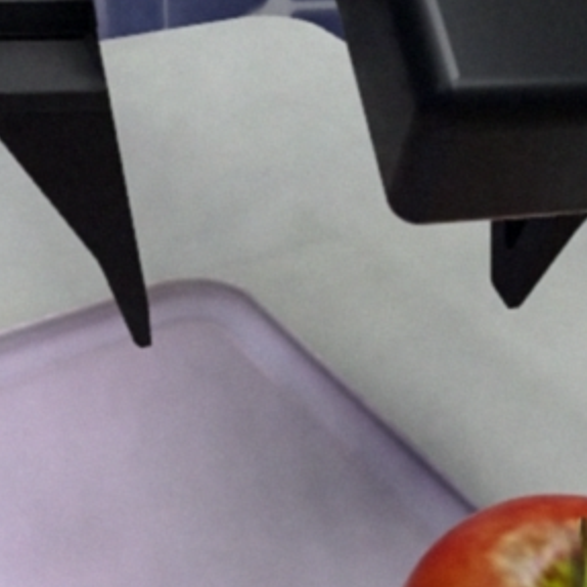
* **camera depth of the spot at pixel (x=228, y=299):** 16.0 inches
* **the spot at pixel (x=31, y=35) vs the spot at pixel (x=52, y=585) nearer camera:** the spot at pixel (x=31, y=35)
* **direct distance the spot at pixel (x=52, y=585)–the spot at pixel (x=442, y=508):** 4.8 inches
